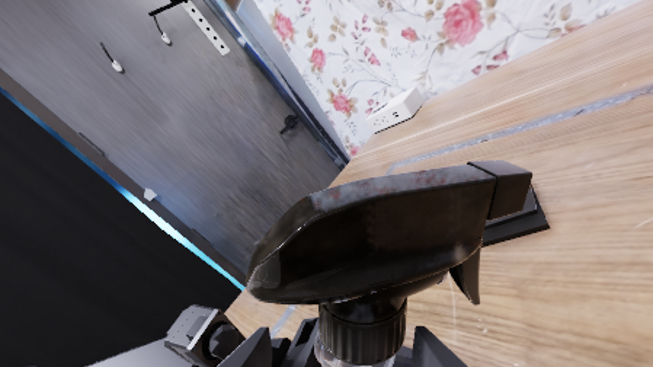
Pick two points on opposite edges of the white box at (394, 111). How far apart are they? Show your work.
Physical span ≈ 15.1 cm
Edge pixels: (369, 125), (422, 97)
Apparent span = sqrt((422 - 369)^2 + (125 - 97)^2) = 60 px
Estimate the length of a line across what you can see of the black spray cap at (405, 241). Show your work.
Physical span ≈ 7.9 cm
Edge pixels: (301, 305), (526, 169)
Apparent span = sqrt((526 - 301)^2 + (305 - 169)^2) = 263 px
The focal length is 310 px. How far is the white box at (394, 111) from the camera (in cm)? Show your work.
Depth = focal length * physical span / apparent span = 310 * 15.1 / 60 = 78.0 cm
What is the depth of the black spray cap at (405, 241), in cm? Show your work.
Depth = focal length * physical span / apparent span = 310 * 7.9 / 263 = 9.3 cm
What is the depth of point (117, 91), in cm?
150.4
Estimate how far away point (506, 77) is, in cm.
55.5
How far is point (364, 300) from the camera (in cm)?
9.0
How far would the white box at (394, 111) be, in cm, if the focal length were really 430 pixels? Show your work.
Depth = focal length * physical span / apparent span = 430 * 15.1 / 60 = 108.2 cm
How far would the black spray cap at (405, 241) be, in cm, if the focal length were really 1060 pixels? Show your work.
Depth = focal length * physical span / apparent span = 1060 * 7.9 / 263 = 31.8 cm
